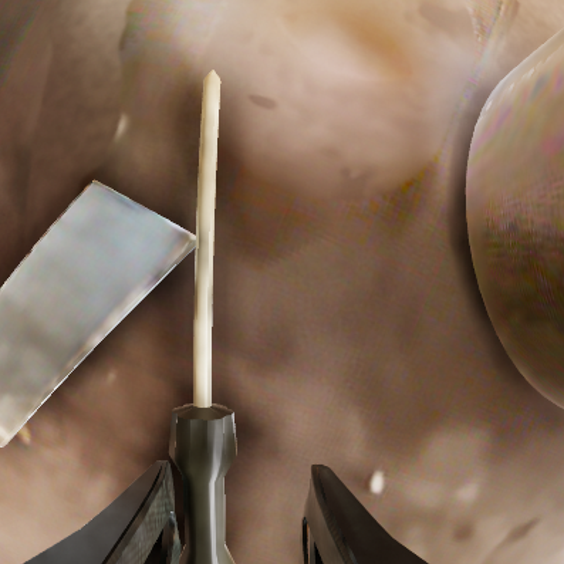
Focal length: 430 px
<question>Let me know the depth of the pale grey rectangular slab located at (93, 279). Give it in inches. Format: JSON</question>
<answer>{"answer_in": 3.7}</answer>
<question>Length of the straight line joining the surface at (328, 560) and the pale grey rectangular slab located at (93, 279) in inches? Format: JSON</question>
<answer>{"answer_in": 3.1}</answer>
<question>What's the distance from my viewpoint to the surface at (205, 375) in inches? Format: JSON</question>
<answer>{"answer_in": 3.6}</answer>
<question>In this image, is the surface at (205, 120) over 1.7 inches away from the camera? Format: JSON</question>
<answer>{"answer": true}</answer>
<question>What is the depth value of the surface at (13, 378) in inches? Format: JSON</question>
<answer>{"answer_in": 3.6}</answer>
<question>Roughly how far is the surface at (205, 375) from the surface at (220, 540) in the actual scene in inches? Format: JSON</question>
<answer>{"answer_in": 1.7}</answer>
